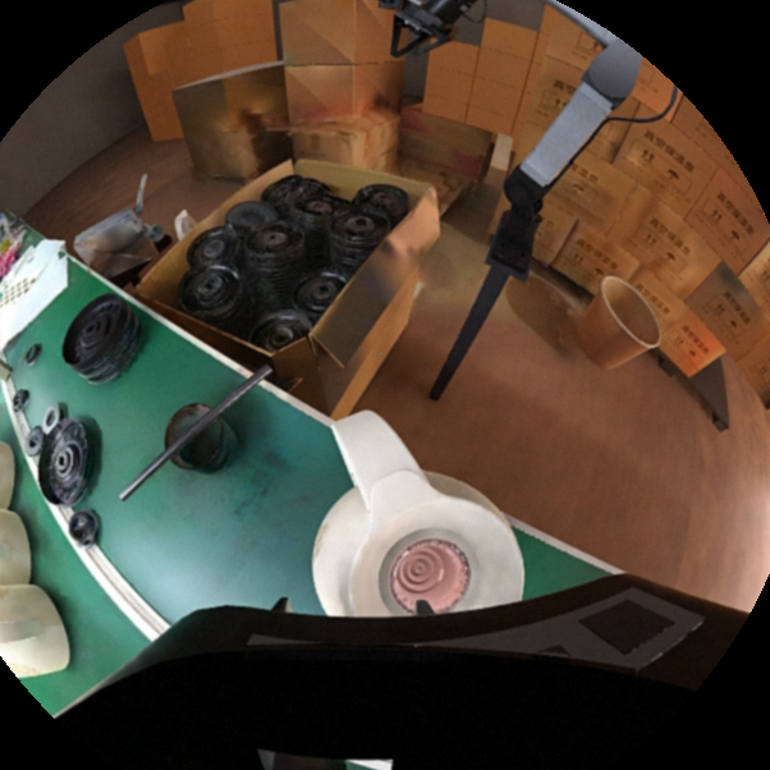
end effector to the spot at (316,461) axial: 23.1 cm
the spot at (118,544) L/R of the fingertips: left
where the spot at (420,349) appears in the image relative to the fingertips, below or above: above
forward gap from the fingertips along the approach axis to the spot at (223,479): 21.2 cm
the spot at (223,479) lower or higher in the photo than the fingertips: higher
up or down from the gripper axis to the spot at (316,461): down
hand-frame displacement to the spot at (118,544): 31.5 cm to the left, 15.3 cm down and 14.2 cm forward
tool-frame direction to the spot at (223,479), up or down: down
